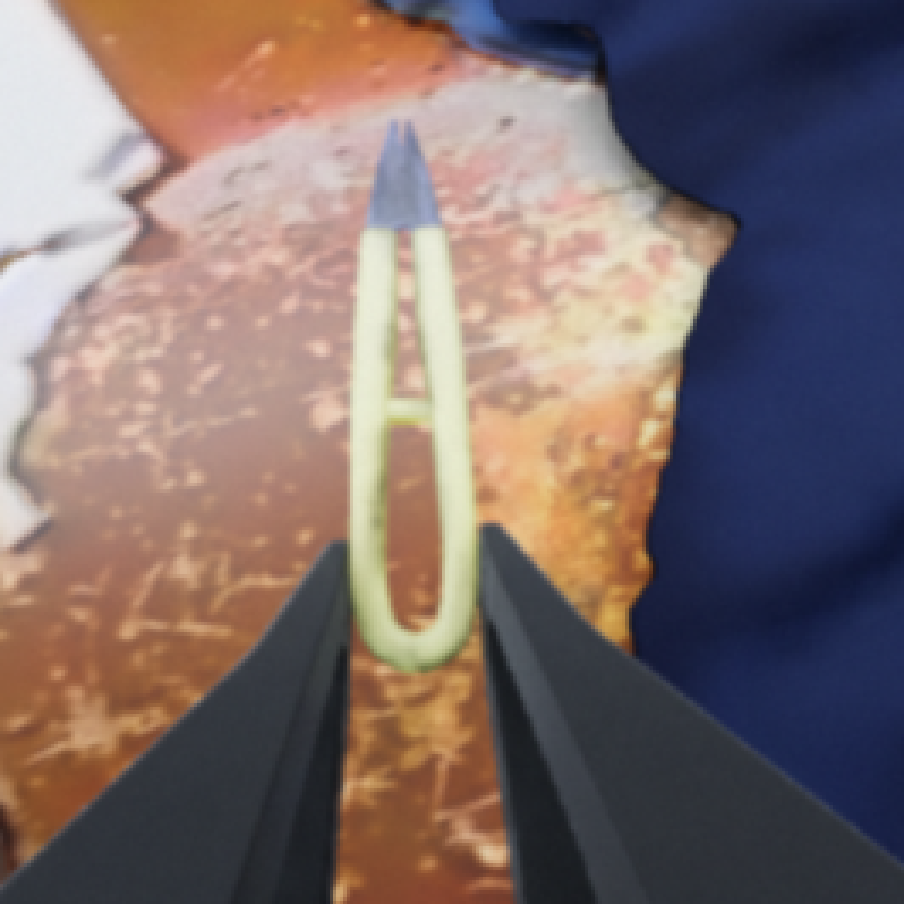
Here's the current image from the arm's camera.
How wide is the yellow handled thread snips, so I know how far to open the claw, in mm?

20

depth from camera for the yellow handled thread snips
Use mm.

100

